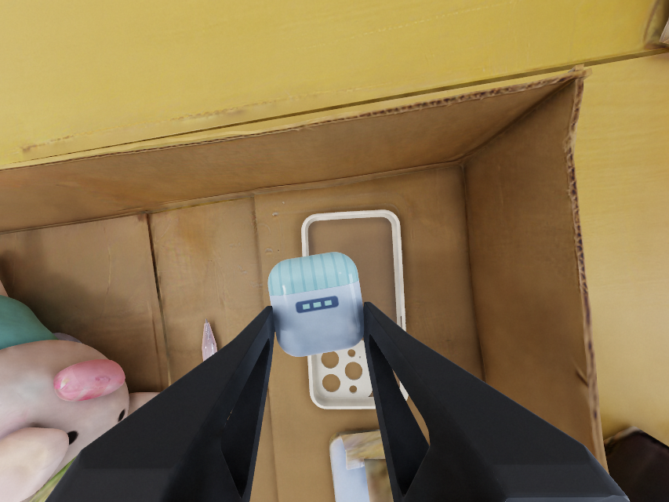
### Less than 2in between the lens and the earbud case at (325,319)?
no

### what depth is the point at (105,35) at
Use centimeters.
19.4cm

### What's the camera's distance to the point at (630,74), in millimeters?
206mm

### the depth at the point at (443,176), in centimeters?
19.4cm

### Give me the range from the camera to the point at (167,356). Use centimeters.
18.6cm

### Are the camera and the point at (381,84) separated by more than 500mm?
no

